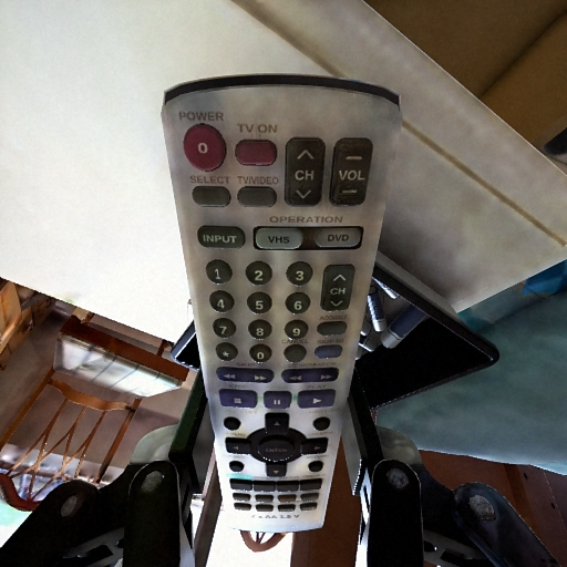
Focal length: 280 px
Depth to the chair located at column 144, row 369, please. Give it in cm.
Approx. 111.3cm.
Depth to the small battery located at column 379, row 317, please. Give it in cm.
Approx. 21.5cm.
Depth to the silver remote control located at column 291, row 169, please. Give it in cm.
Approx. 5.9cm.
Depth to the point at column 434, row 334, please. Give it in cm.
Approx. 21.7cm.
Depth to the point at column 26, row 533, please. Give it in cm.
Approx. 6.4cm.
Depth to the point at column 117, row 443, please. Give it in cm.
Approx. 130.9cm.
